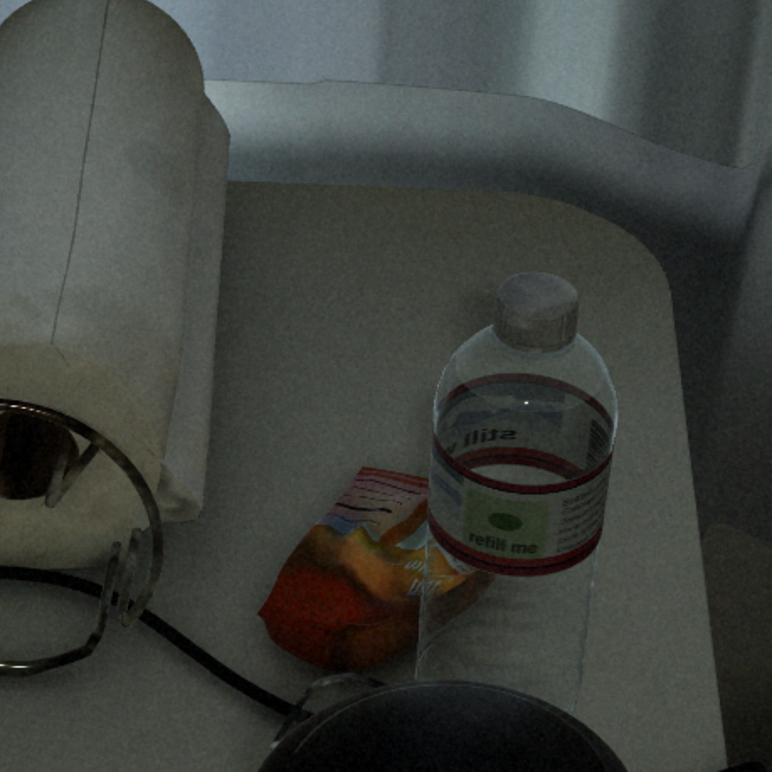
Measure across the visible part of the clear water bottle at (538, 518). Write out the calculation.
Actual size ≈ 6.2 cm
Opposite edges: (427, 503), (601, 527)
Size in the image = sqrt((601 - 427)^2 + (527 - 503)^2) = 176 px
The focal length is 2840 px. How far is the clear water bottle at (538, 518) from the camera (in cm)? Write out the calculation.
Distance = focal length * actual size / size in the image = 2840 * 6.2 / 176 = 100.0 cm
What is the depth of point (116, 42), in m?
1.277
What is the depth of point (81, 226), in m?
1.161
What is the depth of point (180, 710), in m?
1.085
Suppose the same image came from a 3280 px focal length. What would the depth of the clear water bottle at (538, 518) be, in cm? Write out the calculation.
Distance = focal length * actual size / size in the image = 3280 * 6.2 / 176 = 115.5 cm
